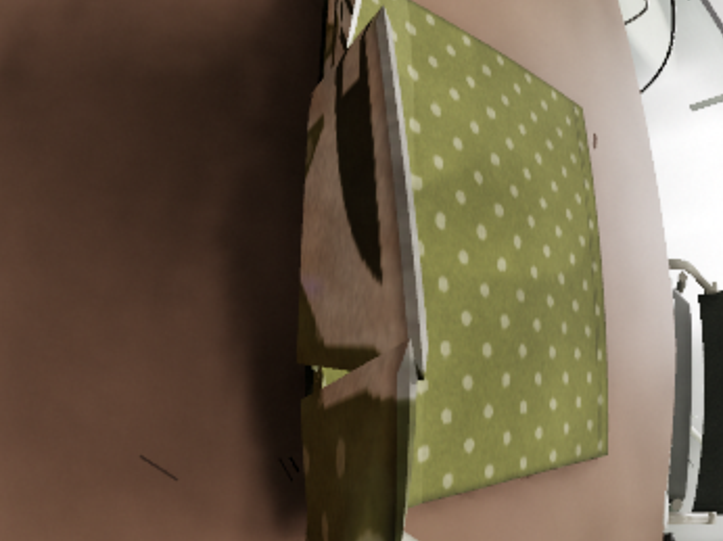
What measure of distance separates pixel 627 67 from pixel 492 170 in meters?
0.385

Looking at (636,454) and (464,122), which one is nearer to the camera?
(464,122)

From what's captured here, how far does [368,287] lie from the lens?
0.115 metres

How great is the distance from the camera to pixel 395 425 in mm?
93

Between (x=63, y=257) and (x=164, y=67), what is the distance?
99 mm

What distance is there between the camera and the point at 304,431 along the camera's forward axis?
0.152 meters

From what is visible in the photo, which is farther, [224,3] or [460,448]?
[460,448]

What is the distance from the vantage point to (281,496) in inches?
8.92

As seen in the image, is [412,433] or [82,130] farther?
[82,130]

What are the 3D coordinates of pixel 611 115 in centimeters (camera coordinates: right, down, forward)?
(26.0, -16.3, 51.8)

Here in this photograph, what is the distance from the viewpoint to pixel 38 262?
18.2cm

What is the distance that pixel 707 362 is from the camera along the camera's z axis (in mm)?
1208

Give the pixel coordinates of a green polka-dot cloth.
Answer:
(471,293)

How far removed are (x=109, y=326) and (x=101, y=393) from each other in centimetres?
2.6

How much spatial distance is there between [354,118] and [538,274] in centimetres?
26.7

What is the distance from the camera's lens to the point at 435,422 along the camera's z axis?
0.930 ft

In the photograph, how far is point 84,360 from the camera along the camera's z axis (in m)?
0.187

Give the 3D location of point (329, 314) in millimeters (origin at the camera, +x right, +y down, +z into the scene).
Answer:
(-8, 11, 136)
